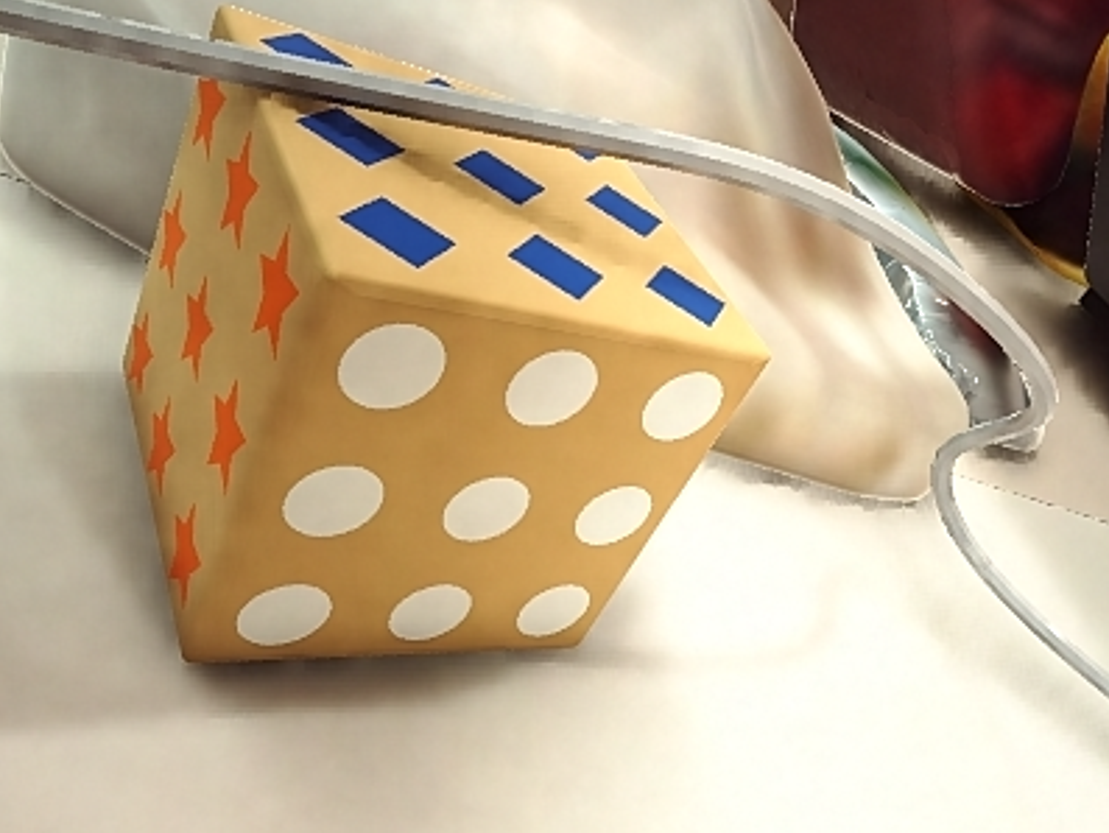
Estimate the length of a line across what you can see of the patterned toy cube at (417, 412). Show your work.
Actual size ≈ 8.3 cm
Opposite edges: (123, 355), (698, 467)
Apparent size = √((698 - 123)² + (467 - 355)²) = 586 px
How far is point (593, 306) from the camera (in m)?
0.120
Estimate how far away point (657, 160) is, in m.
0.129
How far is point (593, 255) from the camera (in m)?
0.130
